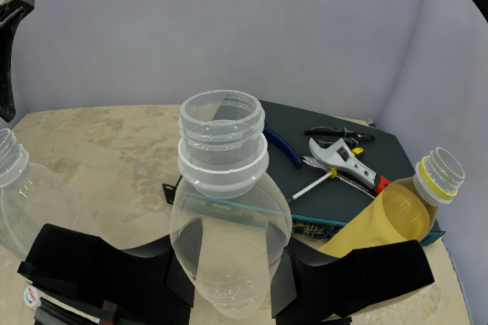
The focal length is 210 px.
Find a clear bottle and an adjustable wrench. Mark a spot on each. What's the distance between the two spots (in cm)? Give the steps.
Clear bottle: pixel (216, 230), depth ≈ 7.2 cm
Adjustable wrench: pixel (352, 167), depth ≈ 28.5 cm
Gap across the image ≈ 17.2 cm
Depth gap = 28.5 - 7.2 = 21.3 cm
Straight-line distance = √(gap across the image² + depth gap²) = √(17.2² + 21.3²) = 27.4 cm
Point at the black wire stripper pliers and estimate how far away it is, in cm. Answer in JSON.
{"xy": [357, 139], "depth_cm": 38.4}
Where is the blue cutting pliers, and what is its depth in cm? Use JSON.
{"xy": [291, 151], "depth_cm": 32.1}
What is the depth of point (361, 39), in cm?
41.3
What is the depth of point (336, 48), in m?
0.436
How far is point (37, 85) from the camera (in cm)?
41.1
